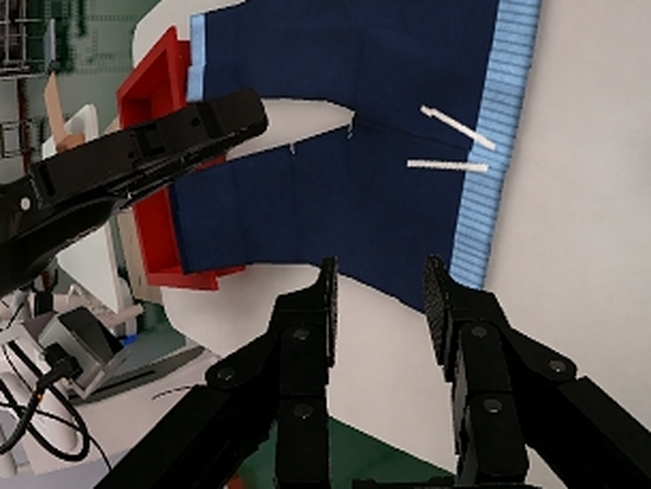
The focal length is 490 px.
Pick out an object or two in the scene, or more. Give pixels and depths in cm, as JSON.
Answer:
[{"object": "trousers", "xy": [445, 105], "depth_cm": 35.2}]

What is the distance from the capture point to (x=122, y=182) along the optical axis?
24.3 cm

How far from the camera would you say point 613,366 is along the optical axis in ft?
0.945

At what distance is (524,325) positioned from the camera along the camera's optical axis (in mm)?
341

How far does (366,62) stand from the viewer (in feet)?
1.309

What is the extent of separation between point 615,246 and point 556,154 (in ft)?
0.238

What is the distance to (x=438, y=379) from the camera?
1.375ft

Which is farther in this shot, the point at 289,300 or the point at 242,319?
the point at 242,319

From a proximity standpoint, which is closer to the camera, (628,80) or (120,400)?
(628,80)

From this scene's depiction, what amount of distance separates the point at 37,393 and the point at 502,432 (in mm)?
243

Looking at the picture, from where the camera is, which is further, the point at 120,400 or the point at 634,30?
the point at 120,400

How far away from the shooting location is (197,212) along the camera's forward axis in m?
0.586

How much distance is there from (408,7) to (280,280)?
349mm

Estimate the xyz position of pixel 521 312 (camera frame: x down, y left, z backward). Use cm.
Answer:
(5.1, -14.5, -34.1)

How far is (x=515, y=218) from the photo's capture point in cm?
33.1

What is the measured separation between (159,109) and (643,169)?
736 millimetres

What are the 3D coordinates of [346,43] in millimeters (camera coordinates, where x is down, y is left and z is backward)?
(-181, -18, -417)

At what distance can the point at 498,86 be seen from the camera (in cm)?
31.3
